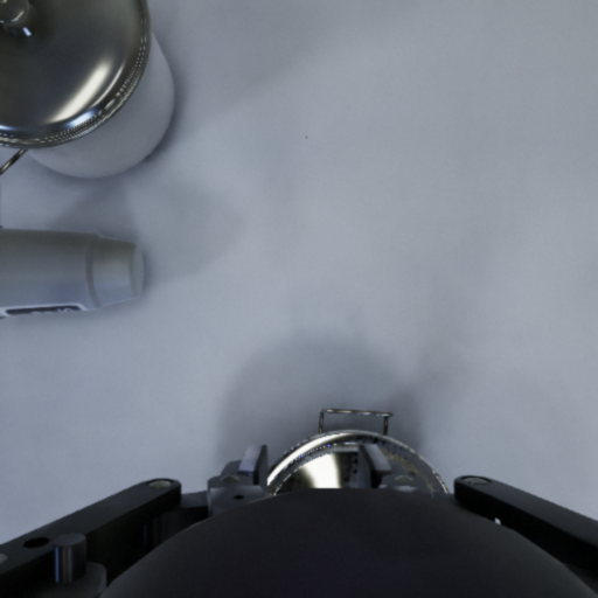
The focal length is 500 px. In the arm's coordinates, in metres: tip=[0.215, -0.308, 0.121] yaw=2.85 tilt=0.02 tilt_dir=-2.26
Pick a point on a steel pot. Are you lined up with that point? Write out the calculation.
Steel pot: at (353, 412)
Where the gripper would land: (309, 444)
Error right in the picture ≈ 0.019 m
Error up in the picture ≈ 0.015 m
Picture right, in the arm's axes = (cos(yaw), sin(yaw)) = (cos(2.85), sin(2.85)) = (-0.958, 0.287)
Picture up, in the arm's axes = (-sin(yaw), cos(yaw)) = (-0.287, -0.958)
Move = error right × picture right + error up × picture up = 0.019 × (-0.958, 0.287) + 0.015 × (-0.287, -0.958) = (-0.023, -0.009) m
New position = tip + move = (0.215, -0.308) + (-0.023, -0.009) = (0.192, -0.317) m
Length of the move = √((-0.023)² + (-0.009)²) = 0.025 m
Lined up (within 0.02 m)? 0.025 ≥ 0.02, so no
